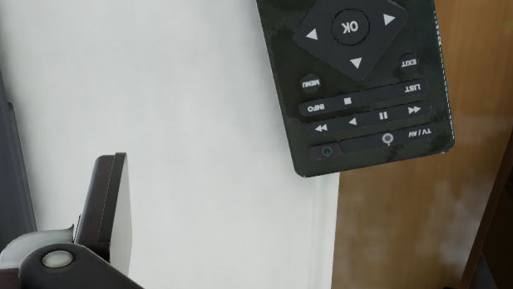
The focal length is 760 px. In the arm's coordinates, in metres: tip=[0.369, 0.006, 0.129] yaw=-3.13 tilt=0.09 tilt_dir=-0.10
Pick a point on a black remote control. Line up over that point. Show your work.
Black remote control: at (353, 88)
Going straight down, the gripper lands at: (304, 60)
Offset right in the image ~ 0.017 m
Offset up in the image ~ -0.010 m
Image right, in the arm's axes = (cos(yaw), sin(yaw)) = (cos(-3.13), sin(-3.13)) = (-1.000, -0.012)
Image up, in the arm's axes = (-sin(yaw), cos(yaw)) = (0.012, -1.000)
Move = offset right * image right + offset up * image up = 0.017 * (-1.000, -0.012) + (-0.010) * (0.012, -1.000) = (-0.017, 0.010) m
Goal = tip + move = (0.369, 0.006) + (-0.017, 0.010) = (0.352, 0.016) m
Distance to move = sqrt((-0.017)**2 + 0.010**2) = 0.01972 m
Lined up to begin with (within 0.02 m)? 0.01972 < 0.02, so yes
